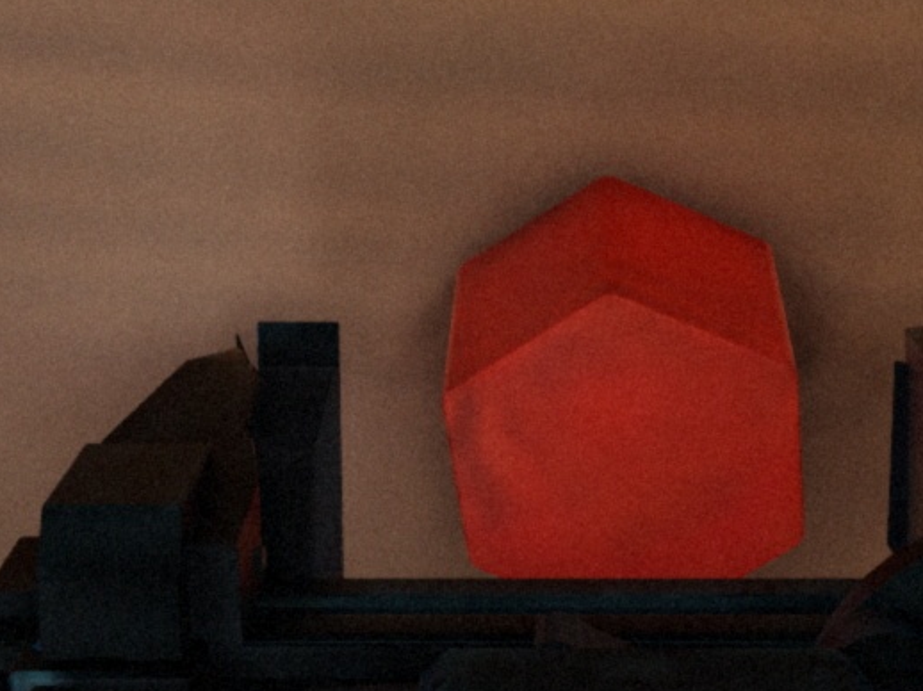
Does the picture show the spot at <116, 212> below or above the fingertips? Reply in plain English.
In the picture, the spot at <116, 212> is above the fingertips.
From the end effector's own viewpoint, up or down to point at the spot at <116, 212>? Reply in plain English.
Needs to go up.
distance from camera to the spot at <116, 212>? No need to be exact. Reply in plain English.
Somewhere near 8 inches.
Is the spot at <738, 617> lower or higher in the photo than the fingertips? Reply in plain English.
In the photo, the spot at <738, 617> appears lower than the fingertips.
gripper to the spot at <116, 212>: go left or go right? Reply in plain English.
Left, I think.
